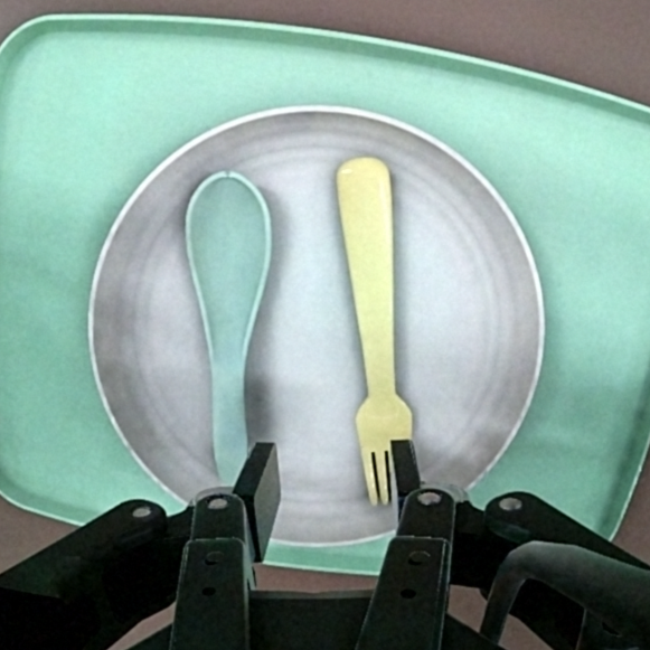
camera-to-yellow fork seen at (x=363, y=223) distance (metres): 0.210
the light green spoon seen at (x=244, y=242) camera depth (metres): 0.218
closest between the surface at (x=116, y=576) and the surface at (x=26, y=255): surface at (x=116, y=576)
the light green spoon seen at (x=244, y=242) / the yellow fork seen at (x=363, y=223) distance (metres): 0.052
the surface at (x=19, y=31) depth value (metres): 0.194
the surface at (x=253, y=225) camera range (metres): 0.214
the surface at (x=408, y=603) range from camera (metres): 0.074
